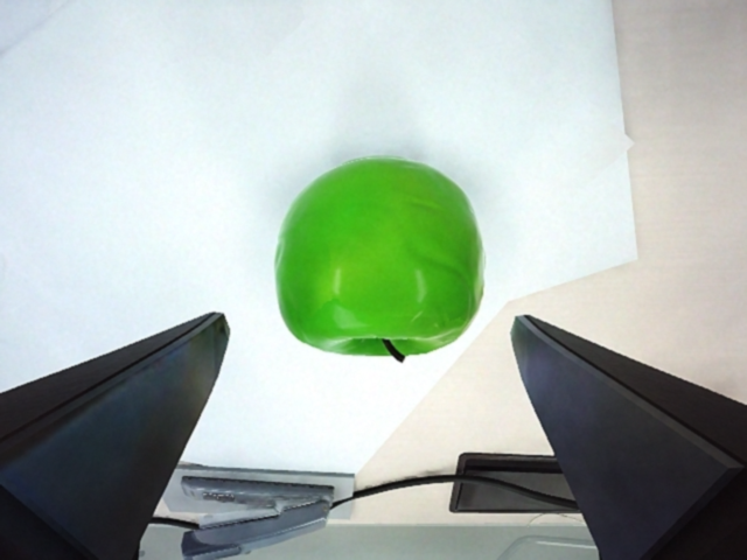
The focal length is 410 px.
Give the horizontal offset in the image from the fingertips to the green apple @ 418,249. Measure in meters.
right 0.01 meters
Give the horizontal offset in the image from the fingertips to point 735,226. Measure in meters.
right 0.17 meters
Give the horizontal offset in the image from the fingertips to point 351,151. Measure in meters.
left 0.01 meters
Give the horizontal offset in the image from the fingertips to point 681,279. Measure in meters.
right 0.16 meters
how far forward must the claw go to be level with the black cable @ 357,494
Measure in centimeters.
10 centimeters
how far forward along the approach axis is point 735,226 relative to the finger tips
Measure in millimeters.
84 millimeters
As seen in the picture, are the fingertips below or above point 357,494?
above
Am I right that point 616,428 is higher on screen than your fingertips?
no
